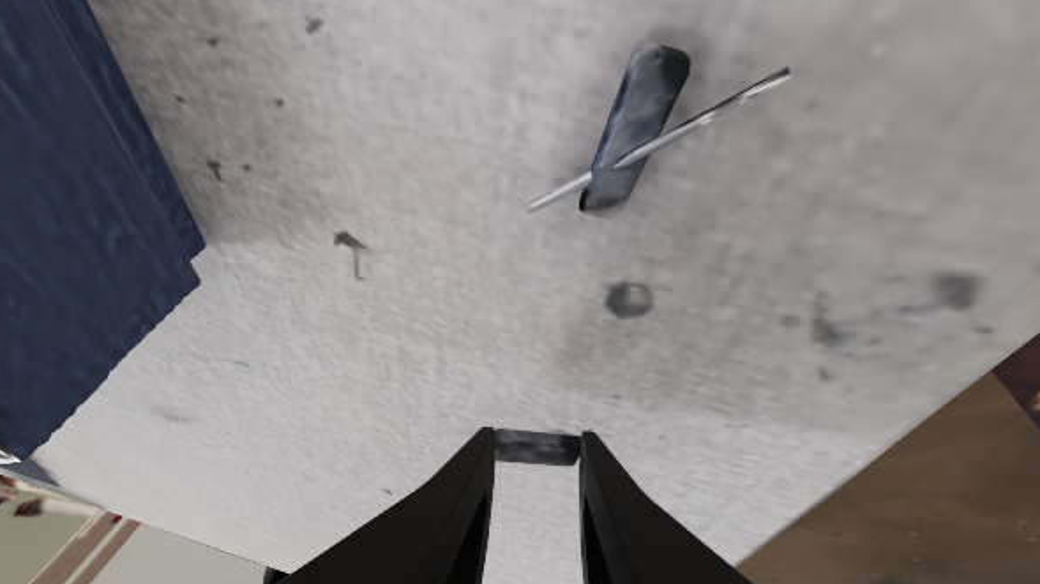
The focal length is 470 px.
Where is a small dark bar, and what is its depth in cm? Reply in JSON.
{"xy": [654, 60], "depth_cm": 6.5}
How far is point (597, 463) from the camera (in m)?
0.091
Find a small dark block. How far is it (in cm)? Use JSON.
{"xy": [511, 447], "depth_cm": 11.2}
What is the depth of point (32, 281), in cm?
8.0
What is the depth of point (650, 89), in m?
0.067
